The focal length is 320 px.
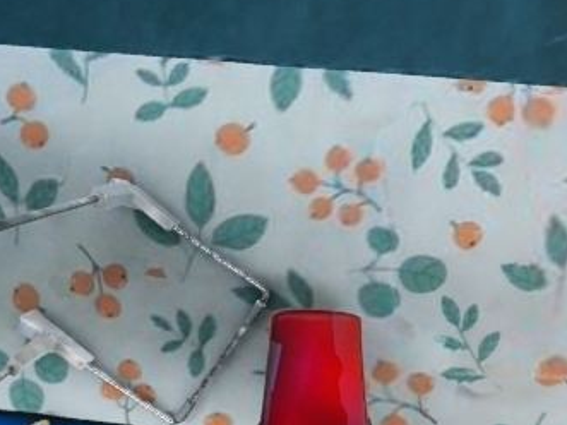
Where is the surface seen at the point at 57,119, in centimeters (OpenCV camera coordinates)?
(-17.4, -7.0, 28.8)

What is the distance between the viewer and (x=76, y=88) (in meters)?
0.28

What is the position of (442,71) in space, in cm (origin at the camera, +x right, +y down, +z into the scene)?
(11.6, -9.9, 22.9)

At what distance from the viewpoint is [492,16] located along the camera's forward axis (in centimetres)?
22.2

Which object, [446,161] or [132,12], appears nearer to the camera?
[446,161]

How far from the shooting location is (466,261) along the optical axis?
0.22 meters

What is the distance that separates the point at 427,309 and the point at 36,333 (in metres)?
0.32

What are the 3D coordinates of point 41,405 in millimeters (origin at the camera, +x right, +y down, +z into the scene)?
(-213, 175, 299)

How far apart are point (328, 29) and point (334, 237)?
0.491 ft

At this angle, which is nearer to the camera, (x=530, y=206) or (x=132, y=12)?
(x=530, y=206)

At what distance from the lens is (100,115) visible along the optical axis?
0.28 metres

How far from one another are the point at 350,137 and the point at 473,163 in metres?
0.09

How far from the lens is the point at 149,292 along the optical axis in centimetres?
27.6

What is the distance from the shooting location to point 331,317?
173 millimetres

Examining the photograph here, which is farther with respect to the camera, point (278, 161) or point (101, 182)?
point (101, 182)

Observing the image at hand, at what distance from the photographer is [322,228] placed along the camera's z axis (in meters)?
0.25

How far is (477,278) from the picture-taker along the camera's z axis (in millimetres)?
222

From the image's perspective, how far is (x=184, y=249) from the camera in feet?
0.88

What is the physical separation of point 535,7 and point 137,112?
295 millimetres

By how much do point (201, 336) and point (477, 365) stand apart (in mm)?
224

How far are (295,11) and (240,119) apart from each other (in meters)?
0.09
